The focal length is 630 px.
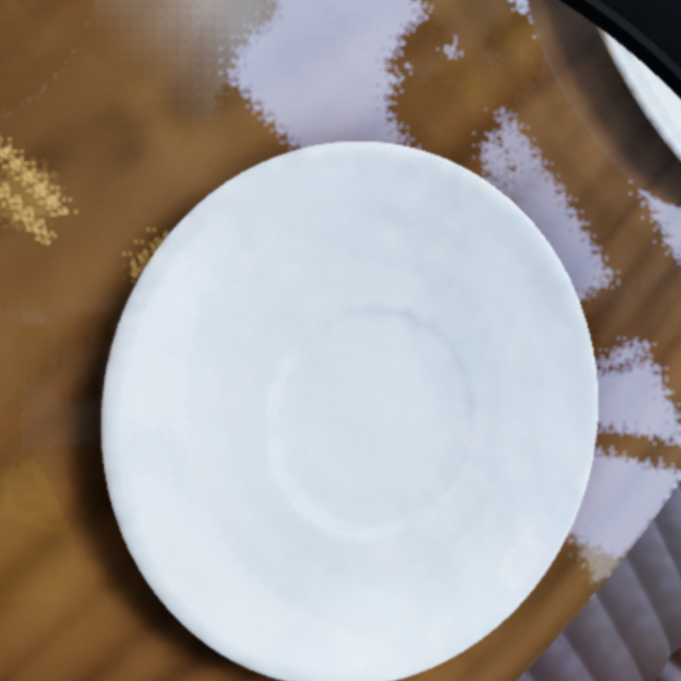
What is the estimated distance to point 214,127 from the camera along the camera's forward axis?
0.460ft

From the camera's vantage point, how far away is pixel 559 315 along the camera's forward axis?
0.163m

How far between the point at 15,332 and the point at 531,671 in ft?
2.206

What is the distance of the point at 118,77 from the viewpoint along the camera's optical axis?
0.132m

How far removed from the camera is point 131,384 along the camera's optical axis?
11.9cm

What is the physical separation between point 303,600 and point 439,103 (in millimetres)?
133

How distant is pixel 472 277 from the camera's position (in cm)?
15.8

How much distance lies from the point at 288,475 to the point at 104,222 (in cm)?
7.0

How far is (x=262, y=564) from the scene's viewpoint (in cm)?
13.5

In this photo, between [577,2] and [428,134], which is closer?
[577,2]

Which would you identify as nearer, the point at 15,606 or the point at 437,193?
the point at 15,606

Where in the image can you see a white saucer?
(377, 476)

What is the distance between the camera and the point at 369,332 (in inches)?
5.89

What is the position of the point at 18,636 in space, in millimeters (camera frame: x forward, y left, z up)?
(119, 73, -67)

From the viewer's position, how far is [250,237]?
0.435ft

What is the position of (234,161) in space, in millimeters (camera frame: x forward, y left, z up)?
(142, 23, 42)

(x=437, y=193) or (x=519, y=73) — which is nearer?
(x=437, y=193)

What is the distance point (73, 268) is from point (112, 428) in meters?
0.037
